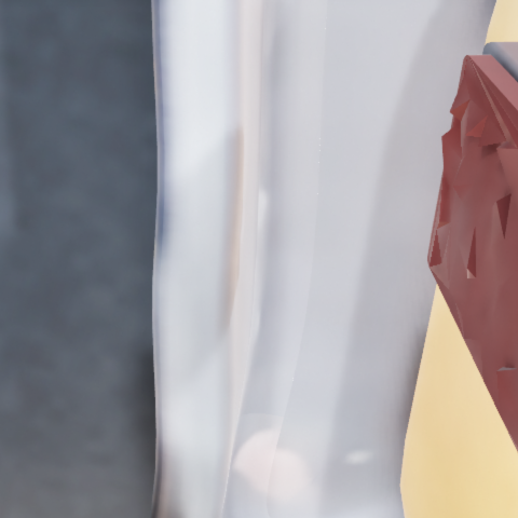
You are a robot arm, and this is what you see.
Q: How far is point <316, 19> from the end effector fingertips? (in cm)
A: I'd put it at 7.5 centimetres.
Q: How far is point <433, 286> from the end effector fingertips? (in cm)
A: I'd put it at 9.5 centimetres.
